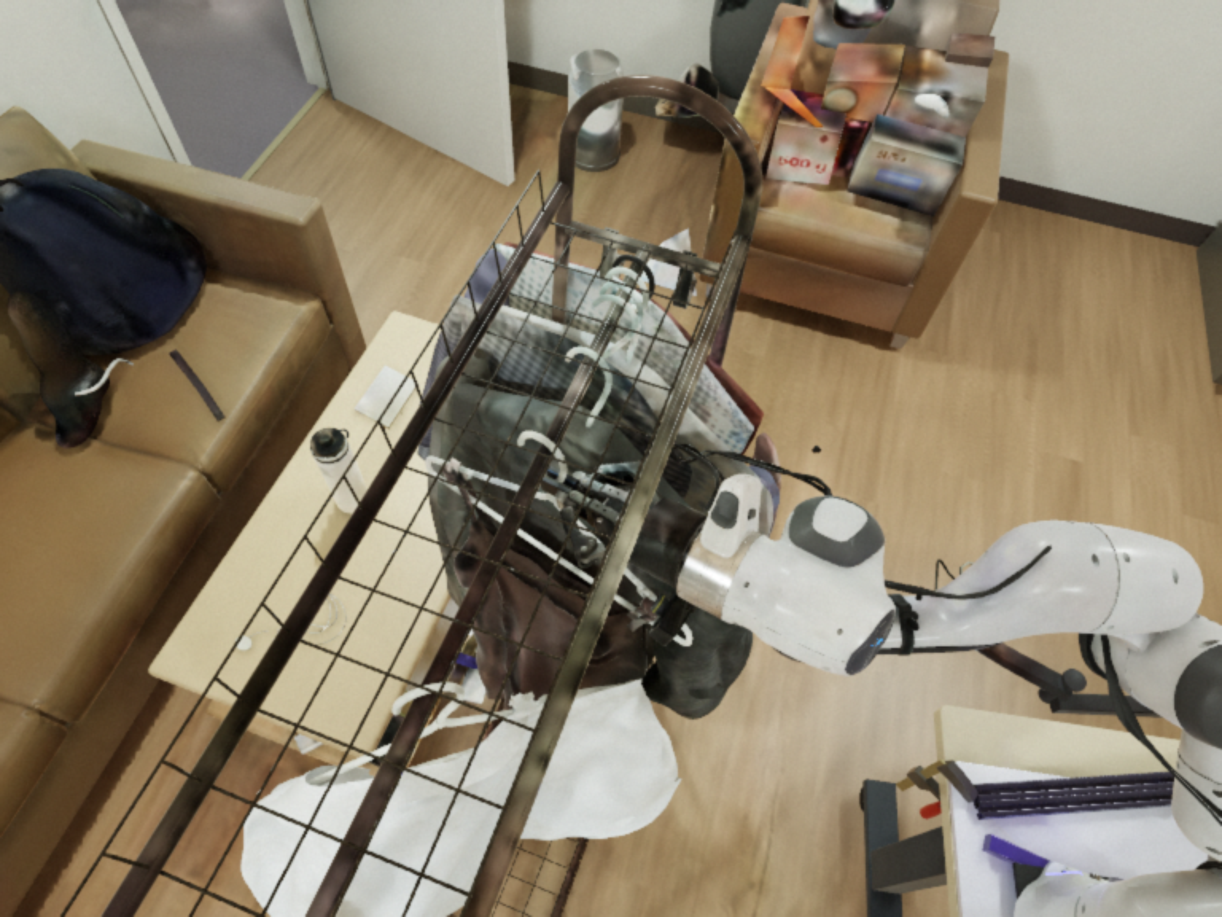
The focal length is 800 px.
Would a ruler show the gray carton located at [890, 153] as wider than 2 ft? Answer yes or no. No.
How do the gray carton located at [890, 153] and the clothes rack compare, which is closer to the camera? The clothes rack.
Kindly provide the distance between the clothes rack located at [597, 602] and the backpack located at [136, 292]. 6.1 ft.
